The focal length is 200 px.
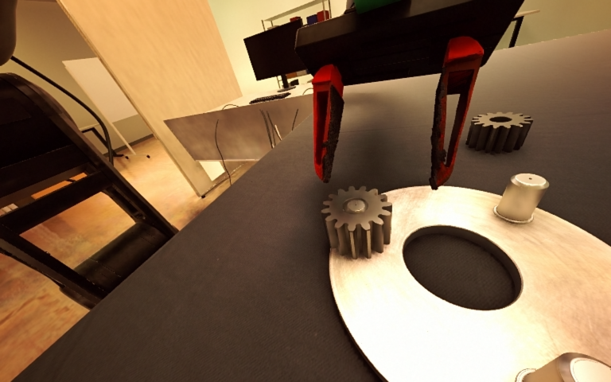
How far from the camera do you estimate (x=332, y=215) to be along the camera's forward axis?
118 mm

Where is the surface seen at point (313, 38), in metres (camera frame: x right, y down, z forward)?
(0.005, -0.092, 0.118)

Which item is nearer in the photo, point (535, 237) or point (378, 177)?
point (535, 237)

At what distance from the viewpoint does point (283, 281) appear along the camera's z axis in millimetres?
127

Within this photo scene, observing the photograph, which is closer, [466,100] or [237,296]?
[466,100]

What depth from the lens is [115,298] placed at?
0.475ft

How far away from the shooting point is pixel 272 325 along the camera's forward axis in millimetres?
107

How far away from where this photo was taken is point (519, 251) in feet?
0.335

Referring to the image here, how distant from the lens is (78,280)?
31.8 centimetres

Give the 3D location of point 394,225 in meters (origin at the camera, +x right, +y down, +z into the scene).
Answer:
(0.060, 0.024, 0.133)

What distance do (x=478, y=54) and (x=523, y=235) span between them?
9.9cm

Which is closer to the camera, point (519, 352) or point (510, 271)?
point (519, 352)

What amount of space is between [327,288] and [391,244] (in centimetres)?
4.8

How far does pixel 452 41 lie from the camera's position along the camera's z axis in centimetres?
9.5

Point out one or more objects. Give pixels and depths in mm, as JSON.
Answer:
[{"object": "silver planetary gear", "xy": [488, 134], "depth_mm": 184}]

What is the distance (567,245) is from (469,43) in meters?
0.112

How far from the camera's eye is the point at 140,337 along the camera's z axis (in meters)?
0.117

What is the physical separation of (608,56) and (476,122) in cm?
40.3
